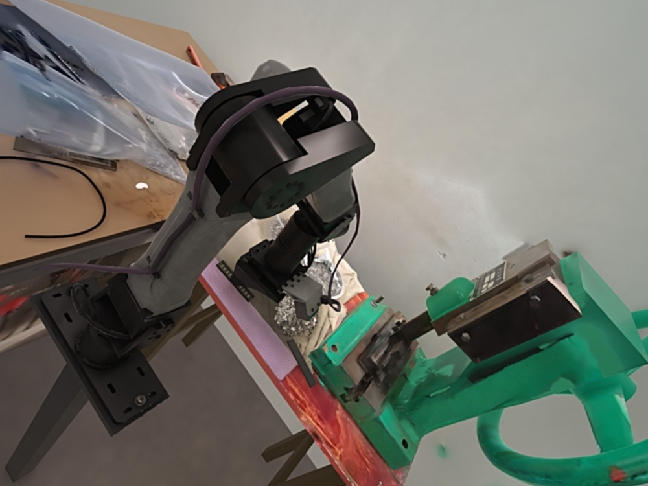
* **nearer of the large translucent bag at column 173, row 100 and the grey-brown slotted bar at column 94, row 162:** The grey-brown slotted bar.
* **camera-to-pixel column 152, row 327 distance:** 43.0 cm.
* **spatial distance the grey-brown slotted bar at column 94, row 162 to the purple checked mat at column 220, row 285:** 30.2 cm.
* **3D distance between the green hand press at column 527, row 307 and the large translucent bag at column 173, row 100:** 72.7 cm.
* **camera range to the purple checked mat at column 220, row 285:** 68.5 cm.
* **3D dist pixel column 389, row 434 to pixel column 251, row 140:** 60.4 cm.
